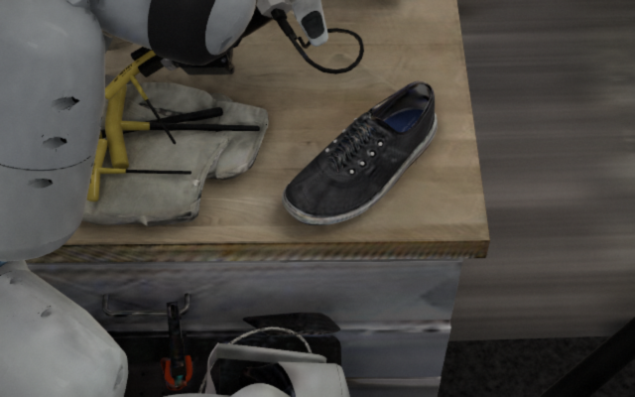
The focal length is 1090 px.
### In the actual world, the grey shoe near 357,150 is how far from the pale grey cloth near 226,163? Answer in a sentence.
The Euclidean distance from the grey shoe near 357,150 to the pale grey cloth near 226,163 measures 0.16 metres.

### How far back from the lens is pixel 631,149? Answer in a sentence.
The estimated depth of pixel 631,149 from the camera is 2.46 metres.

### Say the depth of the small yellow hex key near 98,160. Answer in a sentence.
The small yellow hex key near 98,160 is at a depth of 1.28 metres.

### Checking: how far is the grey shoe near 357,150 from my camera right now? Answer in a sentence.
From the lens, the grey shoe near 357,150 is about 1.27 metres away.

